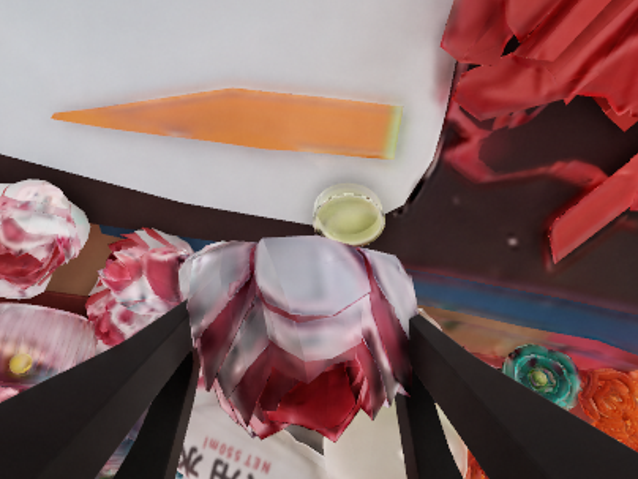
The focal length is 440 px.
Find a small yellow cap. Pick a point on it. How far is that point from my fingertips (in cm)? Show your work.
Where the fingertips would meet: at (299, 318), depth ≈ 11.8 cm
Small yellow cap: at (337, 215), depth ≈ 21.5 cm
Ahead = object depth - fingertip depth = 21.5 - 11.8 = 9.7 cm
Right of the fingertips ≈ 1.6 cm
Down from the fingertips ≈ -2.8 cm
Straight-line distance = √(ahead² + right² + down²) = √(9.7² + 1.6² + (-2.8)²) = 10.2 cm
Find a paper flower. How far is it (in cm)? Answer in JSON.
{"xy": [289, 350], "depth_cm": 8.6}
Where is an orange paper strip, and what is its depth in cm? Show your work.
Position in the image: (237, 109)
Edge pixels: (115, 104), (397, 134)
Size in the image = √((397 - 115)² + (134 - 104)²) = 284 px
True size ≈ 12.1 cm
Distance from the camera = focal length × true size / size in the image = 440 × 12.1 / 284 = 18.7 cm
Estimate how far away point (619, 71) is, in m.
0.138
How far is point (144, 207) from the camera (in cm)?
21.8
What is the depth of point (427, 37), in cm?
17.2
